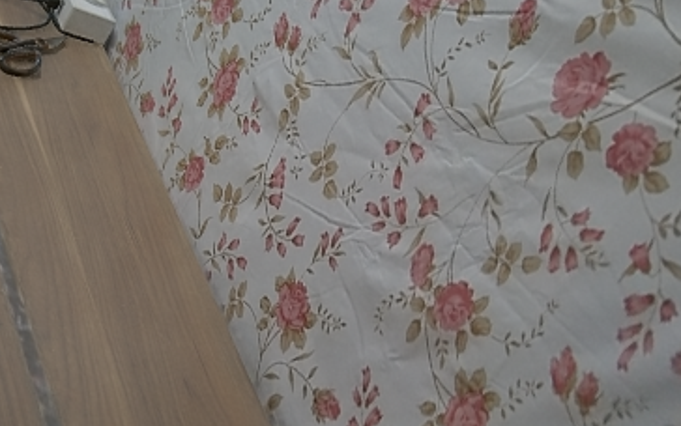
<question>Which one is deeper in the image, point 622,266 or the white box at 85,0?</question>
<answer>white box at 85,0</answer>
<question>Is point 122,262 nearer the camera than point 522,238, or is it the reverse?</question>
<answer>point 522,238</answer>
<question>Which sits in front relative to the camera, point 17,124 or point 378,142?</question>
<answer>point 378,142</answer>
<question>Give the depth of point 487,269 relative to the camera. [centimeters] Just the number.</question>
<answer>111</answer>
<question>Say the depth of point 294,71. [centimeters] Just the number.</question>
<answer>140</answer>
